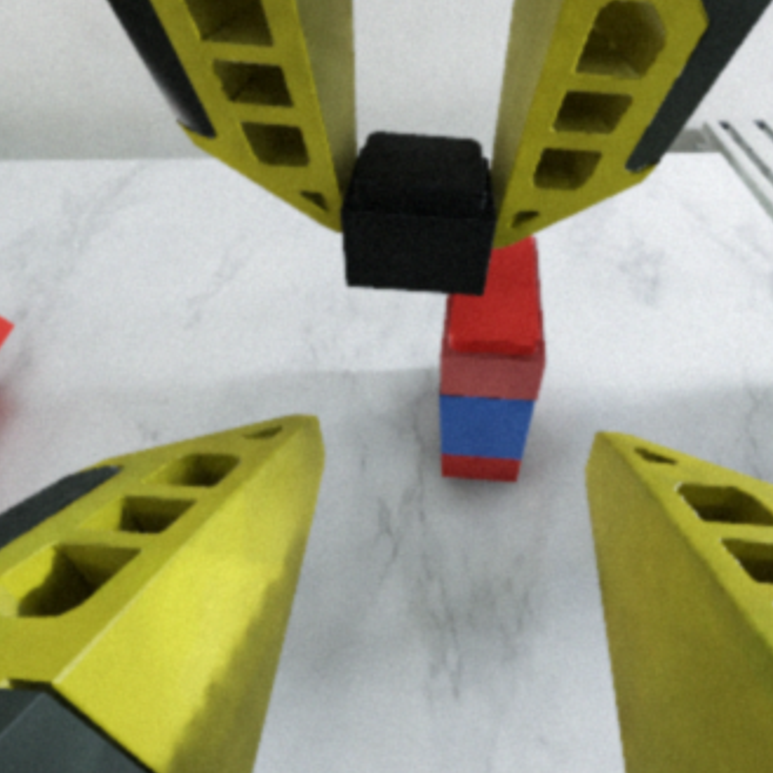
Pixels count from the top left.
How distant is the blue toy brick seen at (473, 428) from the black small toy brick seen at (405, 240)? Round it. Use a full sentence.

The segment joining the black small toy brick seen at (405, 240) and the blue toy brick seen at (473, 428) has a length of 0.09m.

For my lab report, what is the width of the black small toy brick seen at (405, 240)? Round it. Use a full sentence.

The estimated width of the black small toy brick seen at (405, 240) is 0.03m.

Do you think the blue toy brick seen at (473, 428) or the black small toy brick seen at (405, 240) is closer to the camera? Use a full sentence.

Between the blue toy brick seen at (473, 428) and the black small toy brick seen at (405, 240), the one more in the foreground is the black small toy brick.

